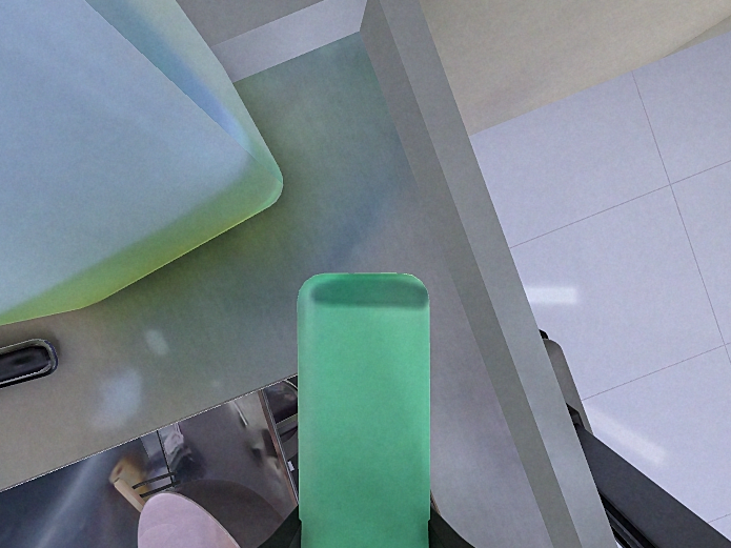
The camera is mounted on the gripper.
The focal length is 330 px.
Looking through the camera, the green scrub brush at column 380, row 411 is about 113 millimetres away.
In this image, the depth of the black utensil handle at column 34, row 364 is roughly 237 millimetres.
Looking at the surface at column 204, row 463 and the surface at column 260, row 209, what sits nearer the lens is the surface at column 260, row 209.
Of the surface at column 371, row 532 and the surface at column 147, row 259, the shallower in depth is the surface at column 371, row 532.
